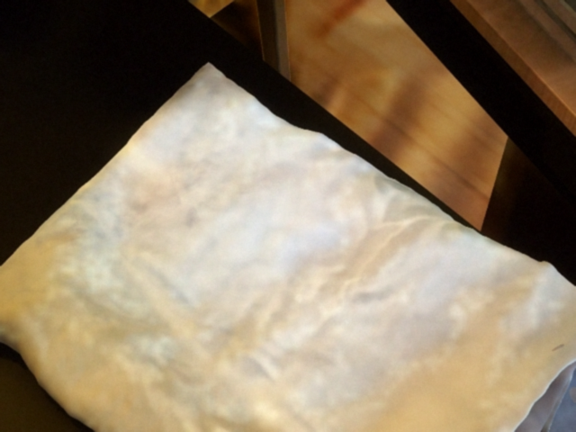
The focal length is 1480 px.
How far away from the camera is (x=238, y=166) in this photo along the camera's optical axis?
3.159ft

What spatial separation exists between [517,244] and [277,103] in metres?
0.341

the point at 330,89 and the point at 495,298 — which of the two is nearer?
the point at 495,298

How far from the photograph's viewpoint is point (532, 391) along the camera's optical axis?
844 millimetres

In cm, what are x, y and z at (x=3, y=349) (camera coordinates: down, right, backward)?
(8.1, -17.2, -89.5)

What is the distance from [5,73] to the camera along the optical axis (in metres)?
1.011

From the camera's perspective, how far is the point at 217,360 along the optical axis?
87.9 cm

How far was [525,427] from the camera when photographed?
33.76 inches

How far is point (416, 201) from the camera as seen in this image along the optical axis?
0.937 metres

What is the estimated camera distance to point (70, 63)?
101.8 centimetres

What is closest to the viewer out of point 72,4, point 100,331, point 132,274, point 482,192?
point 100,331

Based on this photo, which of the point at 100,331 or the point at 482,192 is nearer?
the point at 100,331

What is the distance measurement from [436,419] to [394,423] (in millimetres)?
28

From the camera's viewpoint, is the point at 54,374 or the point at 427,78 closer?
the point at 54,374

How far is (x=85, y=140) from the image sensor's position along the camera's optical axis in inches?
38.70

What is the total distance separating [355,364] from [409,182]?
147 millimetres

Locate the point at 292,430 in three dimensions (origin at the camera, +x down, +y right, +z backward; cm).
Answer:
(12.5, 0.2, -85.9)

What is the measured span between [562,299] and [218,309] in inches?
8.28

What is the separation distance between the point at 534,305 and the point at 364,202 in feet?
0.414

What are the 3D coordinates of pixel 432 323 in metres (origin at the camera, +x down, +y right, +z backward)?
(0.066, 0.088, -0.902)

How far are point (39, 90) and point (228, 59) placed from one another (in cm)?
13.1

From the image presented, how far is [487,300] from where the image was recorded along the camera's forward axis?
2.957 ft

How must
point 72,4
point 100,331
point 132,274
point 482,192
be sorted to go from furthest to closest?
point 482,192 → point 72,4 → point 132,274 → point 100,331
